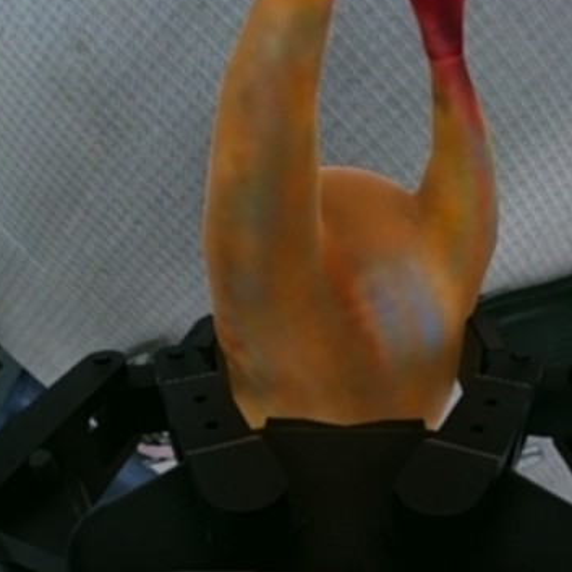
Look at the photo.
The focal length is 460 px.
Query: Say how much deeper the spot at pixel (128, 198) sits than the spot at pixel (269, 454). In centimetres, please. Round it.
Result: Approximately 24 centimetres
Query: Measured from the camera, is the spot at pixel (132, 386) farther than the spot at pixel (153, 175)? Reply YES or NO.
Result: NO
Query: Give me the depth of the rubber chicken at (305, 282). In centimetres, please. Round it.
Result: Approximately 9 centimetres
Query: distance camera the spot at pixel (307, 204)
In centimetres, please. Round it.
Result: Approximately 8 centimetres
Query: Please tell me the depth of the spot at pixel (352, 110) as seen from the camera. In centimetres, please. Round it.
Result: Approximately 25 centimetres
